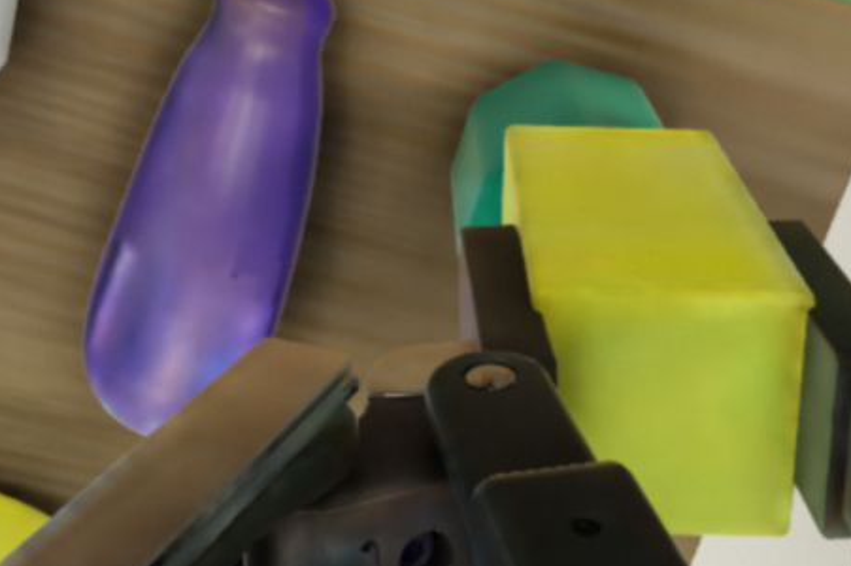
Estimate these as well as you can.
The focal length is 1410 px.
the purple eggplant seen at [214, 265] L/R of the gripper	Left
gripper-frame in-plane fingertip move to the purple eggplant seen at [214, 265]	Left 2.3 inches; down 0.6 inches
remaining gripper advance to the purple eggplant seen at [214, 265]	1.9 inches
